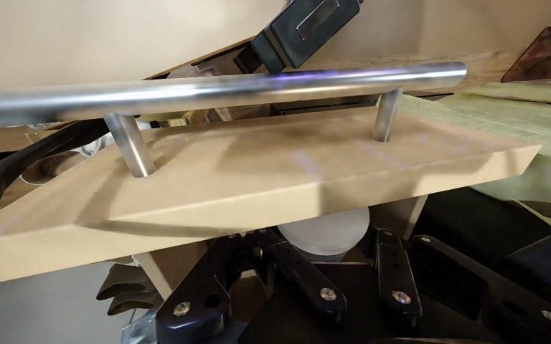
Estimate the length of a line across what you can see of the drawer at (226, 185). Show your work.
True size: about 23.0 cm
Edges: (18, 198), (526, 168)
Size in the image = sqrt((526 - 18)^2 + (198 - 168)^2) = 509 px
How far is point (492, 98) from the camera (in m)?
0.302
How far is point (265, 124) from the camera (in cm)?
15.0
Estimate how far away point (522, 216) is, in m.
0.158
